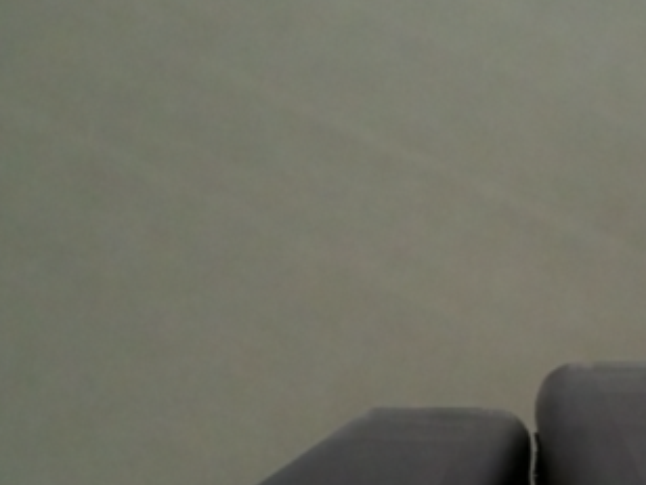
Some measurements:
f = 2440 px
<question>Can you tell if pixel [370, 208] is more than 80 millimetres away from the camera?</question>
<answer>yes</answer>
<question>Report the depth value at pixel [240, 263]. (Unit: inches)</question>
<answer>7</answer>
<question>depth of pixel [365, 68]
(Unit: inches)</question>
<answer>8</answer>
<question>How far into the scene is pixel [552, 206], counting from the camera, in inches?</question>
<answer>8</answer>
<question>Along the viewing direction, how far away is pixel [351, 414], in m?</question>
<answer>0.17</answer>
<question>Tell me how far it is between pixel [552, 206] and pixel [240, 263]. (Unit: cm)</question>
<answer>3</answer>
